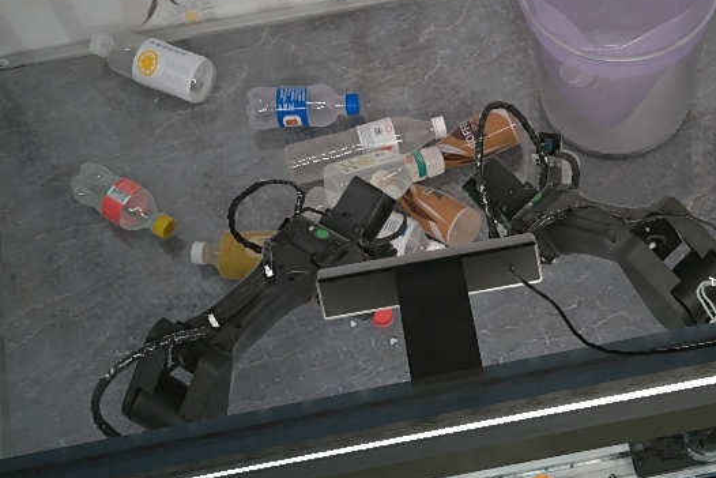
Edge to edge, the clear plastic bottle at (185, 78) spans 0.07 meters.
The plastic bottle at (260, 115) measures 0.05 meters across.
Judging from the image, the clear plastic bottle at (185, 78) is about 0.17 meters long.
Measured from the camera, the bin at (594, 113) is 2.18 meters away.
